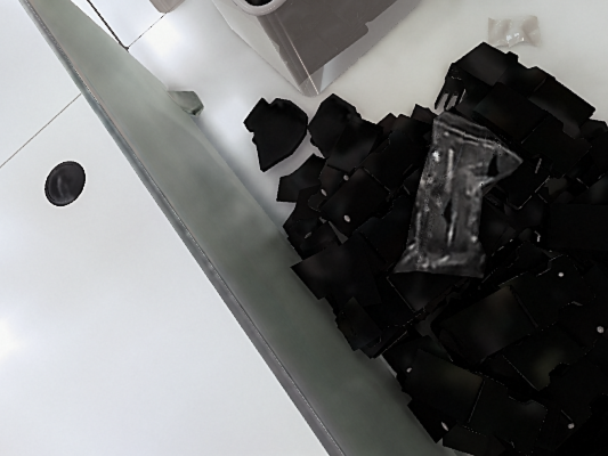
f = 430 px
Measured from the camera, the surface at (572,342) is 0.345 metres away.
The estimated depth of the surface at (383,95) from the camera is 0.545 metres.
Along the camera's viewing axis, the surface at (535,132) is 0.414 metres out.
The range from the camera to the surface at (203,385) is 0.527 metres.
